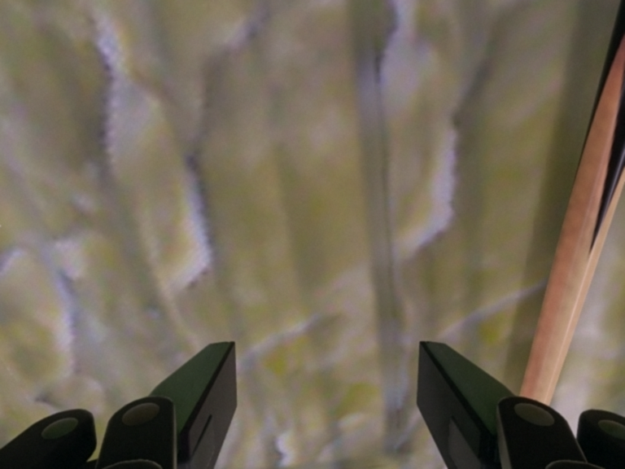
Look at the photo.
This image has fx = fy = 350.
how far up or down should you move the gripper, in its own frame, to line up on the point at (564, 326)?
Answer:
down by 0.5 in
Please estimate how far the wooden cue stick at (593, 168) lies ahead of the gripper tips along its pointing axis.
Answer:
1.7 in
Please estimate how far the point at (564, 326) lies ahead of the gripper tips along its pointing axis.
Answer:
2.2 in
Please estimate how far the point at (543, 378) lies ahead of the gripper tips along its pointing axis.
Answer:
2.5 in
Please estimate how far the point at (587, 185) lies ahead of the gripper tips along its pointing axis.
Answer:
1.8 in
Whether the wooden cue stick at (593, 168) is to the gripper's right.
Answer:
yes
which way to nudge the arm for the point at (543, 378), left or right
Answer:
right
